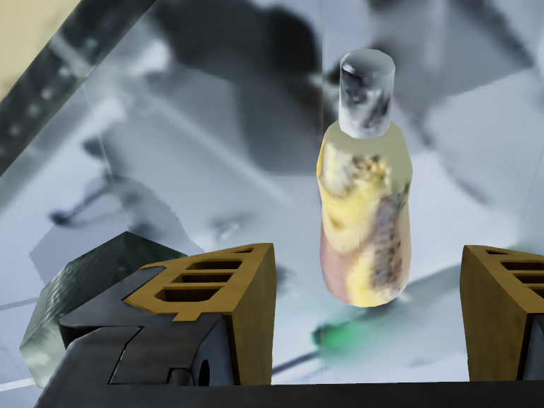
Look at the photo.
Q: In the gripper frame, how far must I translate up or down so I'm aligned with the stubby red yellow screwdriver near (368, 182)?
A: up: 1.9 cm
Q: In the gripper frame, how far must I translate up or down so I'm aligned with point (115, 281)?
A: down: 2.5 cm
Q: In the gripper frame, how far must I translate up or down so I'm aligned with point (91, 275)?
A: down: 2.9 cm
Q: Relative to my fingertips, how far to the side is point (115, 281)?
A: left: 8.1 cm
